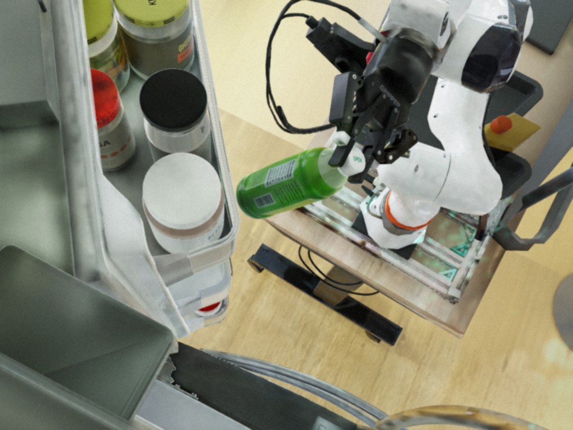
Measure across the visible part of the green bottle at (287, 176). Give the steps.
True size ≈ 6.7 cm
Edge pixels: (281, 159), (299, 207)
Size in pixels = sqrt((299 - 281)^2 + (207 - 159)^2) = 51 px
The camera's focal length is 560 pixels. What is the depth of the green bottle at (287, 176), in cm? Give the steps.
Distance = focal length * true size / size in pixels = 560 * 6.7 / 51 = 73.6 cm
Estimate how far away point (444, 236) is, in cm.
151.8
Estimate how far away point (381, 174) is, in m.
1.12
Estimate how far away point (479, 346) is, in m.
2.18
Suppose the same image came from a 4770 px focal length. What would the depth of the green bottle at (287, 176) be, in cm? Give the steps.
Distance = focal length * true size / size in pixels = 4770 * 6.7 / 51 = 626.6 cm
